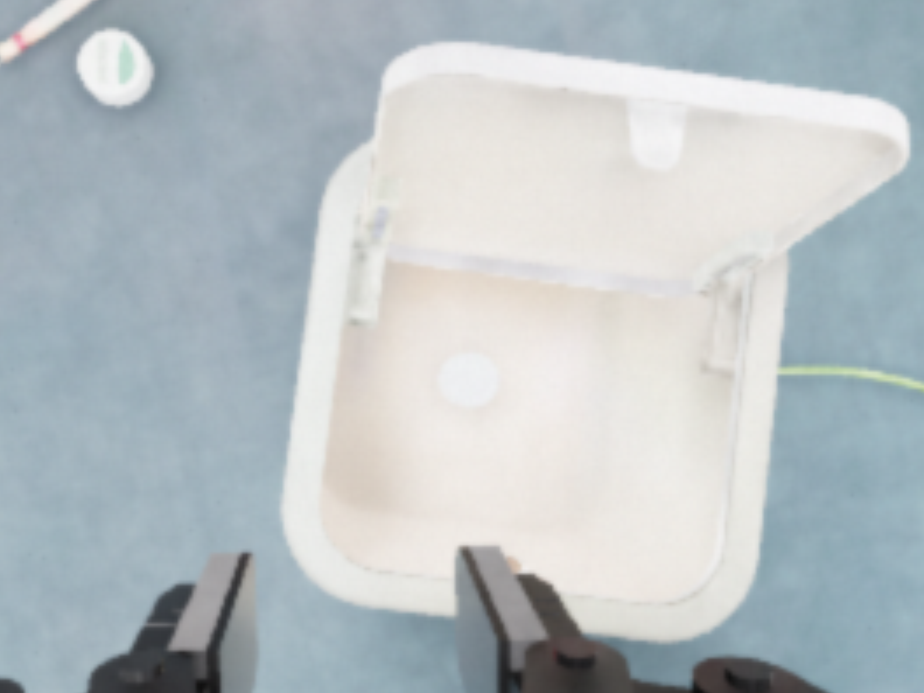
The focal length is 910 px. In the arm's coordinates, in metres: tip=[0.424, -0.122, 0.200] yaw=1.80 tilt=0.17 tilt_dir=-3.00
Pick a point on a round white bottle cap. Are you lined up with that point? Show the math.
Round white bottle cap: at (127, 64)
Going straight down, the gripper lands at: (340, 462)
Error right in the picture ≈ -0.090 m
Error up in the picture ≈ 0.181 m
Picture right, in the arm's axes = (cos(yaw), sin(yaw)) = (cos(1.80), sin(1.80)) = (-0.227, 0.974)
Picture up, in the arm's axes = (-sin(yaw), cos(yaw)) = (-0.974, -0.227)
Move = error right × picture right + error up × picture up = -0.090 × (-0.227, 0.974) + 0.181 × (-0.974, -0.227) = (-0.156, -0.129) m
New position = tip + move = (0.424, -0.122) + (-0.156, -0.129) = (0.268, -0.251) m
Length of the move = √((-0.156)² + (-0.129)²) = 0.202 m
Lined up (within 0.02 m)? 0.202 ≥ 0.02, so no
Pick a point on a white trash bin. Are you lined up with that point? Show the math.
White trash bin: at (687, 180)
Going straight down, the gripper lands at: (340, 462)
Error right in the picture ≈ 0.086 m
Error up in the picture ≈ 0.085 m
Picture right, in the arm's axes = (cos(yaw), sin(yaw)) = (cos(1.80), sin(1.80)) = (-0.227, 0.974)
Picture up, in the arm's axes = (-sin(yaw), cos(yaw)) = (-0.974, -0.227)
Move = error right × picture right + error up × picture up = 0.086 × (-0.227, 0.974) + 0.085 × (-0.974, -0.227) = (-0.102, 0.064) m
New position = tip + move = (0.424, -0.122) + (-0.102, 0.064) = (0.322, -0.058) m
Length of the move = √((-0.102)² + 0.064²) = 0.120 m
Lined up (within 0.02 m)? 0.120 ≥ 0.02, so no
